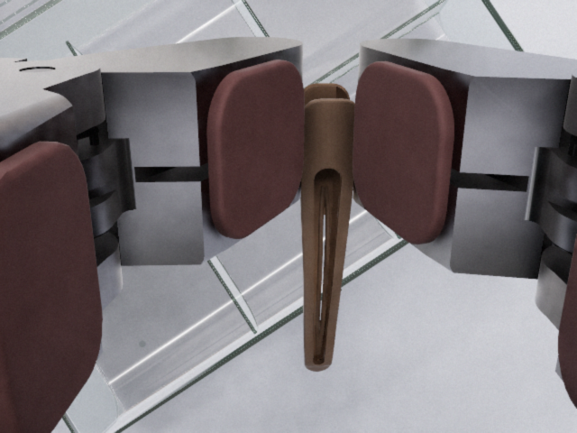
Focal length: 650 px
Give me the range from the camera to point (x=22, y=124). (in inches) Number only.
2.6
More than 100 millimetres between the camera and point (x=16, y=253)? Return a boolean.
False
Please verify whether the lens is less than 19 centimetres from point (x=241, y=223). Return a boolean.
True
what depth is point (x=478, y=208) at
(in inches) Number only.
4.1
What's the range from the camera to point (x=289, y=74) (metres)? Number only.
0.122
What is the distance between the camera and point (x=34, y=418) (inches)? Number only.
2.6
